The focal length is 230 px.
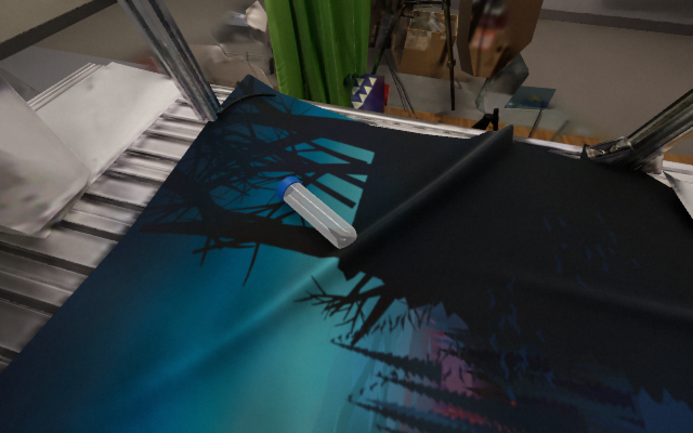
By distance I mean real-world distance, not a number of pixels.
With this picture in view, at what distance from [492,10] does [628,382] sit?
1.604 meters

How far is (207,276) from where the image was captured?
23.2 centimetres

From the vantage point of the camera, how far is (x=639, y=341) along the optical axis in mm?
208

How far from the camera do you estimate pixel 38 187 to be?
23.8 cm

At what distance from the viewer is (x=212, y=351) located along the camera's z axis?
19.1 centimetres

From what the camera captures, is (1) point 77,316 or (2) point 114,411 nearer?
(2) point 114,411

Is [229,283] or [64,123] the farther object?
[64,123]

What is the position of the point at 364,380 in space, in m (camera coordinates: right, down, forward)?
(0.015, 0.139, 0.190)

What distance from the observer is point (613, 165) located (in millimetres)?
317

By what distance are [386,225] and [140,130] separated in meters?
0.395

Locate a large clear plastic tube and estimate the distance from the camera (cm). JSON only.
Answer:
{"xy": [336, 236], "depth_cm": 23.1}

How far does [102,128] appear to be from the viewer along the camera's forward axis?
336mm

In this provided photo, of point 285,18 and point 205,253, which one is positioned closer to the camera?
point 205,253

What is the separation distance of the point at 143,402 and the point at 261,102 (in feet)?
1.294

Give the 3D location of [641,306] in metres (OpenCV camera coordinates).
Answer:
(0.283, 0.087, 0.216)

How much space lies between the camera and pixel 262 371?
0.192 metres

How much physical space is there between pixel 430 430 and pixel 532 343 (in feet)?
0.393

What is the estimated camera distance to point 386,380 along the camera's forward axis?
191 mm
